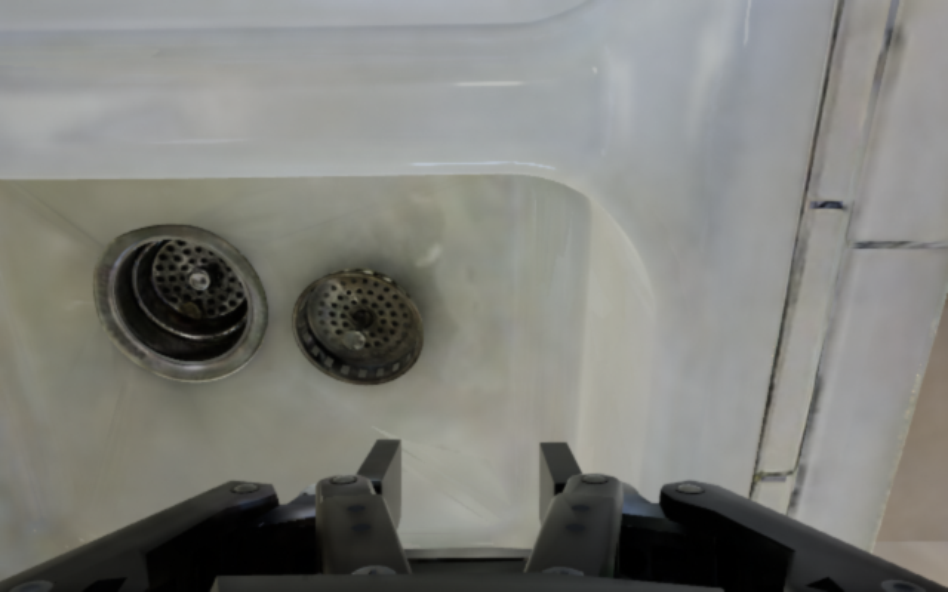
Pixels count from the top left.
Should the arm shift up or down, in the image from its camera, to be aimed at the sink strainer seen at (x=372, y=326)?
[A] down
[B] up
=> [B]
how to center the jaws on the spot at pixel (x=440, y=236)? left or right, up or down, how much
[A] 0.8 in to the left and 2.9 in down
[B] 0.8 in to the left and 2.9 in up
=> [B]
What lateral and vertical jog brings the TCP onto the line toward the spot at pixel (x=599, y=261)?
[A] 2.7 in to the left and 2.3 in down
[B] 2.7 in to the right and 2.3 in down
[C] 2.7 in to the left and 2.3 in up
[D] 2.7 in to the right and 2.3 in up
=> [D]
For the sink strainer seen at (x=372, y=326), what's the left/right correction for the gripper?
[A] 2.5 in to the left
[B] 2.5 in to the right
=> [A]
Looking at the image, is the spot at pixel (x=711, y=18) situated on the gripper's left or right?
[A] right
[B] left
=> [A]
What's the vertical misalignment between the gripper heading and the spot at pixel (x=711, y=18), seen in the wrist cam?
[A] 5.2 in up
[B] 5.2 in down
=> [A]
How far ahead of the fingertips is the sink strainer seen at (x=372, y=326), measured along the gripper's pointing direction?
[A] 16.5 in
[B] 10.7 in
[C] 6.9 in
=> [B]
